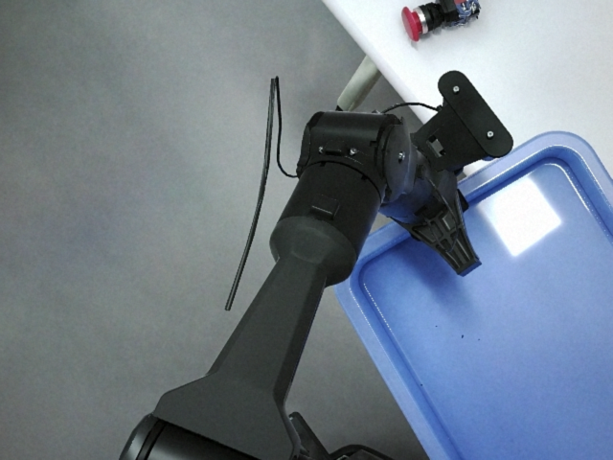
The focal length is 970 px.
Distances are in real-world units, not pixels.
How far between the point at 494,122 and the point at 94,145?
4.083 ft

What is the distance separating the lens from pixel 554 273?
878mm

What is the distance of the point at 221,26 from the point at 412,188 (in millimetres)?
1250

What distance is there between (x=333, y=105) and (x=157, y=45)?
1.204 ft

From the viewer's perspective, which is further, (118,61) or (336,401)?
(118,61)

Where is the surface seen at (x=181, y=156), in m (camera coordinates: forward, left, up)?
(1.838, 0.236, 0.138)

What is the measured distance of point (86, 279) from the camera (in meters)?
1.821

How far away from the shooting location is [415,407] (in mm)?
853

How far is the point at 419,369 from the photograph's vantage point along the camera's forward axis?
0.883 meters

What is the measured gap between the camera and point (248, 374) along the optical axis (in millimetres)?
547

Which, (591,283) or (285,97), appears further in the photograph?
(285,97)

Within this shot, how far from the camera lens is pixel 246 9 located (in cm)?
187.1

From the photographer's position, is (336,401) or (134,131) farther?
(134,131)

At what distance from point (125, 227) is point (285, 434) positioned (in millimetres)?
1344

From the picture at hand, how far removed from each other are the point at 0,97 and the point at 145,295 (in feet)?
1.626

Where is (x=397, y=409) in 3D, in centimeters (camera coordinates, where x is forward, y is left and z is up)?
(171.2, -16.1, -31.6)

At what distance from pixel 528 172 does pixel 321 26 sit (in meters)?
1.034

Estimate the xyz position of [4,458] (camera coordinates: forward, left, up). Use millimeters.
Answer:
(1784, 554, -419)

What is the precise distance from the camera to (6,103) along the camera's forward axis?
1.900 metres

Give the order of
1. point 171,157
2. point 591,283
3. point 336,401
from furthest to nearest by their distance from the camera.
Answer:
point 171,157, point 336,401, point 591,283

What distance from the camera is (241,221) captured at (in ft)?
5.914

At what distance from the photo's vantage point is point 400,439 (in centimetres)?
170.3

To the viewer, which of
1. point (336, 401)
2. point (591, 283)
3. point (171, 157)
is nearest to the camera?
point (591, 283)
